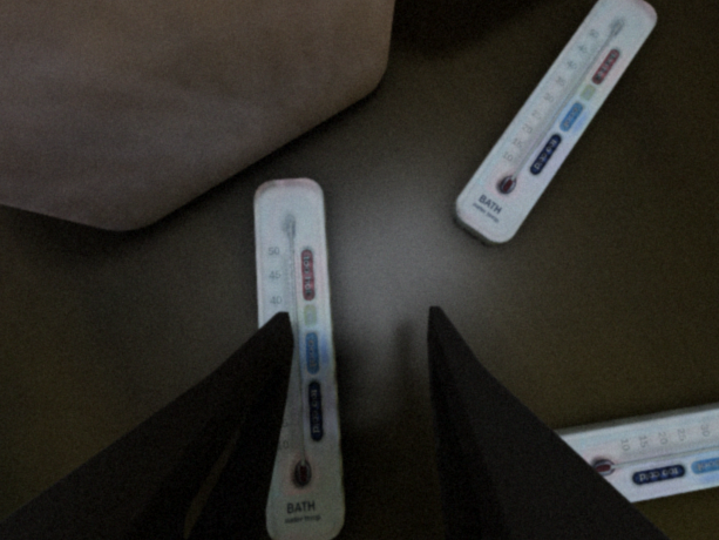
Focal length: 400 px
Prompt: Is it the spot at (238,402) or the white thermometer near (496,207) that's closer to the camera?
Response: the spot at (238,402)

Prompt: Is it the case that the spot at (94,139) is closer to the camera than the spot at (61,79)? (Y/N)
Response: N

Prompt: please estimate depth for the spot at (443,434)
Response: 100 mm

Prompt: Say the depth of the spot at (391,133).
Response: 182 mm

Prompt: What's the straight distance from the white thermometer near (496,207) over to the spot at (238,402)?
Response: 131 mm

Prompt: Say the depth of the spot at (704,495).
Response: 167 mm

